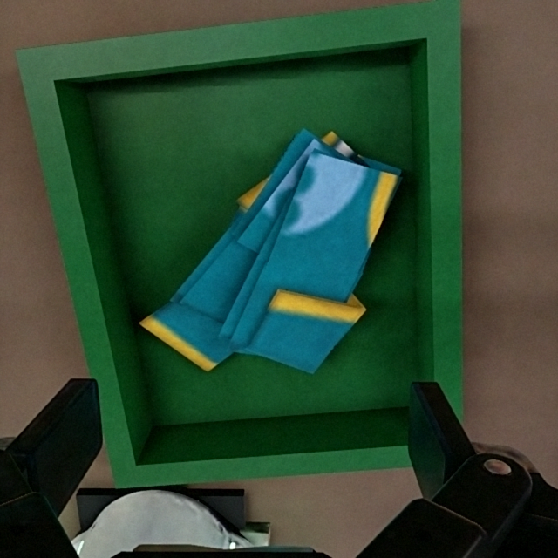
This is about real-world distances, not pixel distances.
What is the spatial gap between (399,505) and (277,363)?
20.0 centimetres

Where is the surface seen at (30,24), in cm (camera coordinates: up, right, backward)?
(19.6, -19.2, -43.1)

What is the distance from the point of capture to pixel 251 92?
43.8 centimetres

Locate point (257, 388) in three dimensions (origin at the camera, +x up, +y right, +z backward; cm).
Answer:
(-10.1, -2.0, -51.7)

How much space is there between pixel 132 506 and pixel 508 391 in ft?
1.21

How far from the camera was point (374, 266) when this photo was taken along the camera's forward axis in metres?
0.48

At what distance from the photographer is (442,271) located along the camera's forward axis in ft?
1.36

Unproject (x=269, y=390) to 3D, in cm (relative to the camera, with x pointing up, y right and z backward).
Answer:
(-10.3, -0.8, -51.8)

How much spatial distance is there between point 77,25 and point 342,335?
12.61 inches

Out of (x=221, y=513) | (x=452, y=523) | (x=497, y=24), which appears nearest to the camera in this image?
(x=452, y=523)

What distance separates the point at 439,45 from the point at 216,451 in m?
0.36

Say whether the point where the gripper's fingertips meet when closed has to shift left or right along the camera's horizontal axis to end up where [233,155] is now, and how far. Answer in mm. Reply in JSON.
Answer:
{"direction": "left", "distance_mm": 31}

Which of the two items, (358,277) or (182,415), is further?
(182,415)

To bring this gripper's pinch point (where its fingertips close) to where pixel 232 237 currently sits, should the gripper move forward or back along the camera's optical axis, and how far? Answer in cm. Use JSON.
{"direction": "forward", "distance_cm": 24.0}

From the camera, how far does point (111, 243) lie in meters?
0.47

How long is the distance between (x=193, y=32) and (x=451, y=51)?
0.562 ft

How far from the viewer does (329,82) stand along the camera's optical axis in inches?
17.08

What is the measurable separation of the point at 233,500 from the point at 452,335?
27.5 cm

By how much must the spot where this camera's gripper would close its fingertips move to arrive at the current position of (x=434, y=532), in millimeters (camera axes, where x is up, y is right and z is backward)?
(-5, 29, 82)

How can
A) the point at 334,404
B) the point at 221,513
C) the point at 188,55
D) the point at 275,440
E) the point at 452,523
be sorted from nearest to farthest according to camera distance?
the point at 452,523, the point at 188,55, the point at 275,440, the point at 334,404, the point at 221,513

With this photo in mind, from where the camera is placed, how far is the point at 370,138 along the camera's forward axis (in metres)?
0.45

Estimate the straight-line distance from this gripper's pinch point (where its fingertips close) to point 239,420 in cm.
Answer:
37.6

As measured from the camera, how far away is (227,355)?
0.48 meters

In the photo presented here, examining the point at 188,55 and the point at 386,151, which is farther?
the point at 386,151

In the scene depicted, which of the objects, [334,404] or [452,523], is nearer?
[452,523]

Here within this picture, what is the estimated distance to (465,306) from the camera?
0.49m

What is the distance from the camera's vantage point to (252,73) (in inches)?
17.06
